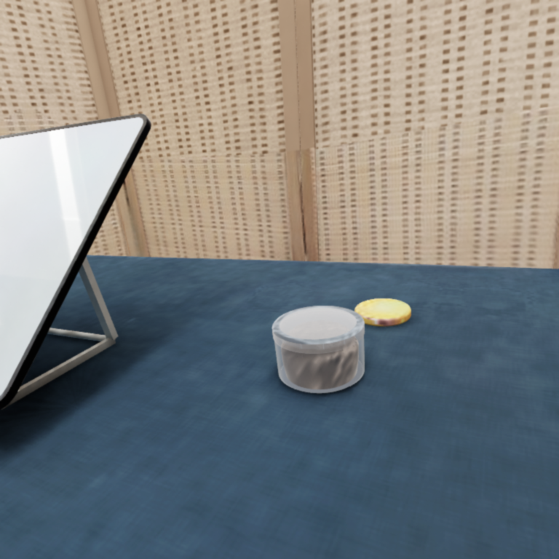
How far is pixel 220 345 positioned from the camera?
1.144 feet

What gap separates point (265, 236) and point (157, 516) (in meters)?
0.827

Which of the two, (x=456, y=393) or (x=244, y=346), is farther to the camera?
(x=244, y=346)

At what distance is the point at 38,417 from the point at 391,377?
9.11 inches

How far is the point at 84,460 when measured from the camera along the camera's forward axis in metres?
0.229

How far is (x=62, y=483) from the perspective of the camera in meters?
0.214

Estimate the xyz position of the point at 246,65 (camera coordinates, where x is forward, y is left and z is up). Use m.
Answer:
(0.880, 0.069, 0.447)

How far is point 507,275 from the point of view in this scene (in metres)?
0.441

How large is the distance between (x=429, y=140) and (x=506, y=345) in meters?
0.547

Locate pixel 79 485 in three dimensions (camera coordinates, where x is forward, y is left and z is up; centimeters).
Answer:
(21.2, 10.0, -10.3)

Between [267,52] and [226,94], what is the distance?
12.4cm

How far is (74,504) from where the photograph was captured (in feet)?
0.655

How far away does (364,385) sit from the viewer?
0.272 metres

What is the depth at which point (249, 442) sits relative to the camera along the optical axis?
0.229m

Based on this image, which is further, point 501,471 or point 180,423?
point 180,423

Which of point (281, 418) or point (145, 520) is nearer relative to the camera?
point (145, 520)

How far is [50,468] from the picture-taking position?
0.740 ft
